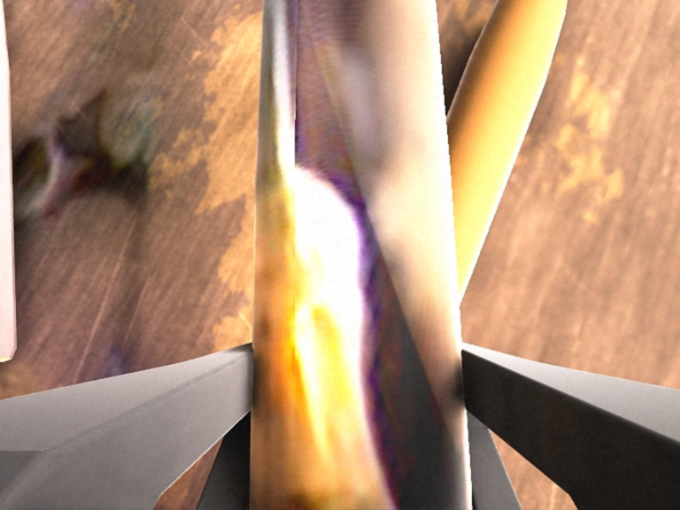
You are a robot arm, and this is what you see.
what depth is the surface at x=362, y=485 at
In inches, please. around 2.9 inches
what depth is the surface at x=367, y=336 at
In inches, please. around 3.1 inches
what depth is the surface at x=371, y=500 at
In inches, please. around 2.9 inches
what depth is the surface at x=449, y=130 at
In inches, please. around 6.7 inches
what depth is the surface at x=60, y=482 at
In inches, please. around 1.4 inches
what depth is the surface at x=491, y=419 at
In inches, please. around 3.0 inches
